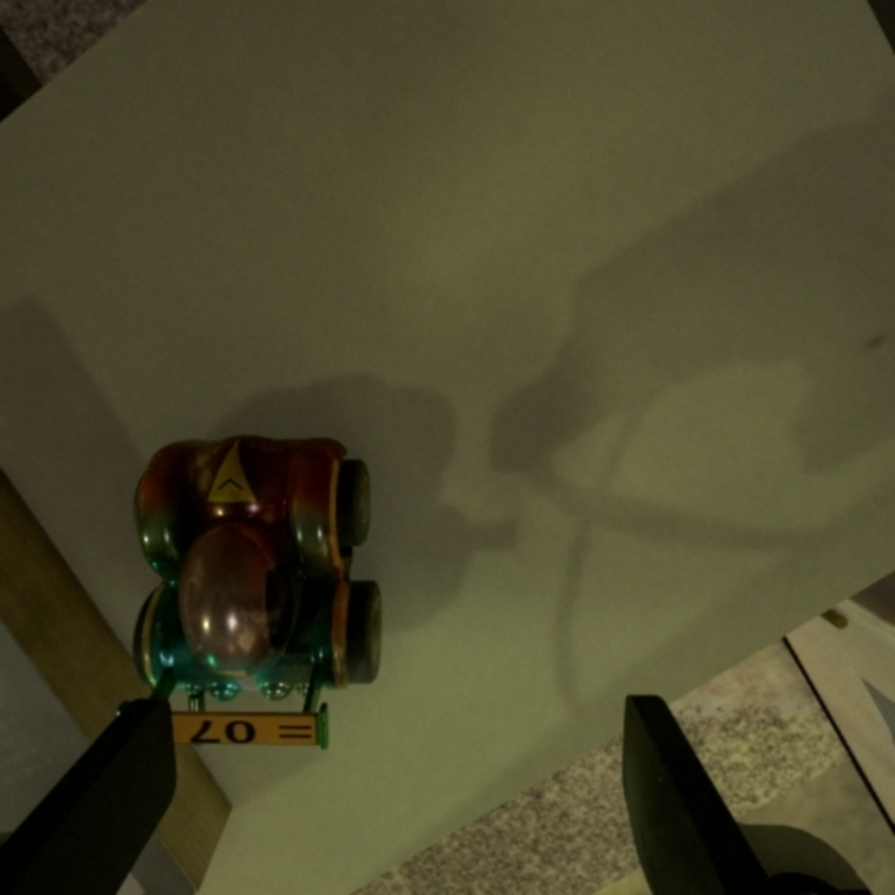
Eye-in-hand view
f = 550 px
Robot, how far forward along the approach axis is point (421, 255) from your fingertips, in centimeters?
5.8 cm
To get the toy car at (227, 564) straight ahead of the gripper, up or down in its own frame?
up
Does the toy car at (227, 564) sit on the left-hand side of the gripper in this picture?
yes
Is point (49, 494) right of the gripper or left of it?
left
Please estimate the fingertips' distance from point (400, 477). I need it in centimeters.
6.8 cm
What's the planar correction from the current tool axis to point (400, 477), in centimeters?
left 0.5 cm / up 3.6 cm
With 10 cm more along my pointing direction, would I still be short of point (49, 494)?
no
